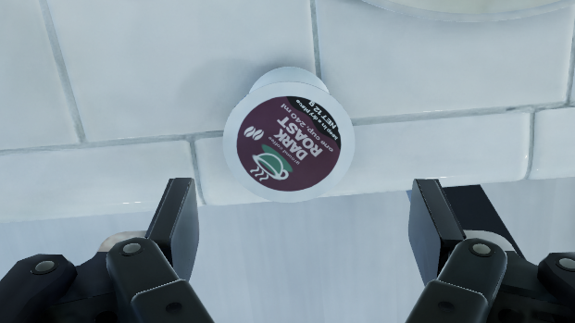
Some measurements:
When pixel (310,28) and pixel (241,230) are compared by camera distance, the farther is pixel (241,230).
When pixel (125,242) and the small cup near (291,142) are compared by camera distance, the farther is the small cup near (291,142).
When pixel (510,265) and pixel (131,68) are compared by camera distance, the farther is pixel (131,68).
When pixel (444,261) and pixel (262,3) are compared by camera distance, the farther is pixel (262,3).
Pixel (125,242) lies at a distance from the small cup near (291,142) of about 97 mm.
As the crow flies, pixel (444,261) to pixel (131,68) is 170 mm.
